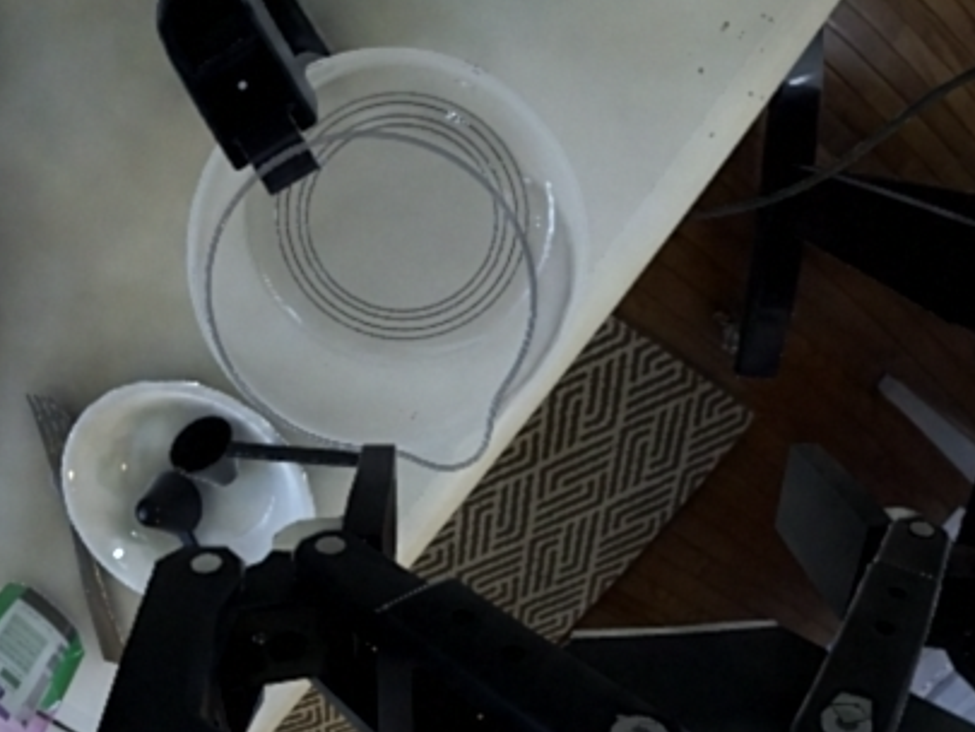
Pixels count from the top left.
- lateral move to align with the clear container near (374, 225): 65 millimetres left
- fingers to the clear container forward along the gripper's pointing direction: 191 millimetres
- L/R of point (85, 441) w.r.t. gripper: left
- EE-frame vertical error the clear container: 25 millimetres up
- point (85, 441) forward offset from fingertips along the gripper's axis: 174 millimetres
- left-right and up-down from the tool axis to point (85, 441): 216 millimetres left, 76 millimetres down
